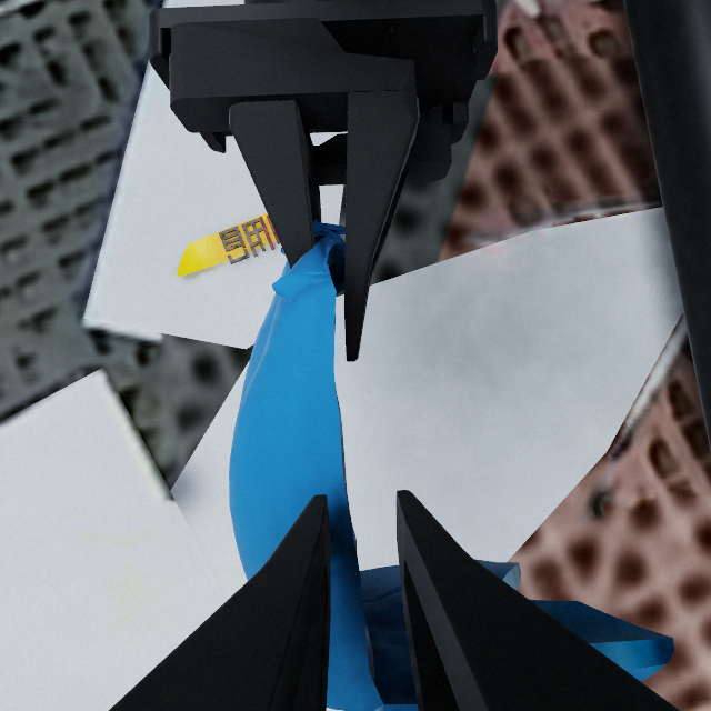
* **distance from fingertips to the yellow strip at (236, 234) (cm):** 31
